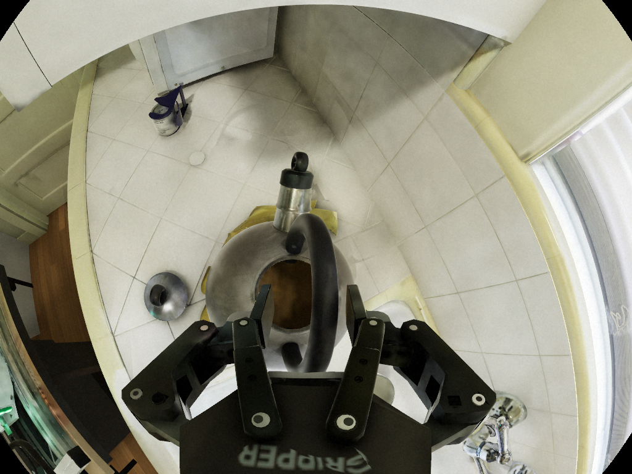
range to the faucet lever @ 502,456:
7 inches.
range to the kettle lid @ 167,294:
13 inches.
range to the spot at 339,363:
21 inches.
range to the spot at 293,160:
10 inches.
